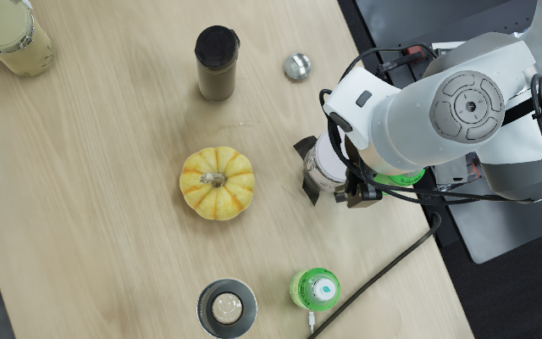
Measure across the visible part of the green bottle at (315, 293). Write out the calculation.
True span: about 6.5 cm
Edges: (315, 267), (315, 311)
Span in pixels = 311 - 267 = 44 px
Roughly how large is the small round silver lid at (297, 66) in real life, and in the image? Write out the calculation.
True span: about 4.9 cm
Edges: (284, 66), (311, 66)
Span in pixels = 311 - 284 = 27 px
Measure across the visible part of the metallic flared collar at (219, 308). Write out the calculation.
True span: about 8.2 cm
Edges: (196, 308), (256, 308)
Span in pixels = 256 - 196 = 60 px
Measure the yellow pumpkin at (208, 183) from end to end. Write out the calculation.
True span: about 12.7 cm
Edges: (179, 183), (254, 183)
Span in pixels = 254 - 179 = 75 px
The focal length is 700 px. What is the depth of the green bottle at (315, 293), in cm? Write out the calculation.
Distance from the camera = focal length * true span / span in pixels = 700 * 6.5 / 44 = 103.4 cm
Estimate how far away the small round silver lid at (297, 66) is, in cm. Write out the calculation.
Distance from the camera = focal length * true span / span in pixels = 700 * 4.9 / 27 = 127.0 cm
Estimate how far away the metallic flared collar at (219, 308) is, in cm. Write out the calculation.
Distance from the camera = focal length * true span / span in pixels = 700 * 8.2 / 60 = 95.7 cm
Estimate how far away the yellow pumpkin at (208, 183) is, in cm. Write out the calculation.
Distance from the camera = focal length * true span / span in pixels = 700 * 12.7 / 75 = 118.5 cm
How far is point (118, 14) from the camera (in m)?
1.271
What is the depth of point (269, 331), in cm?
120.2
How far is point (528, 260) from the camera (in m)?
2.094
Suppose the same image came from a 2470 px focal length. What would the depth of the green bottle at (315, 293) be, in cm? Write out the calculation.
Distance from the camera = focal length * true span / span in pixels = 2470 * 6.5 / 44 = 364.9 cm
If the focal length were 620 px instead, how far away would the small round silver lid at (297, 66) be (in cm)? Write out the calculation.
Distance from the camera = focal length * true span / span in pixels = 620 * 4.9 / 27 = 112.5 cm
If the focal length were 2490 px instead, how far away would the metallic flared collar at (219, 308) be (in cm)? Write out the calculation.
Distance from the camera = focal length * true span / span in pixels = 2490 * 8.2 / 60 = 340.3 cm
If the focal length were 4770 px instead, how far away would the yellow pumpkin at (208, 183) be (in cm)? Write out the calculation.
Distance from the camera = focal length * true span / span in pixels = 4770 * 12.7 / 75 = 807.7 cm
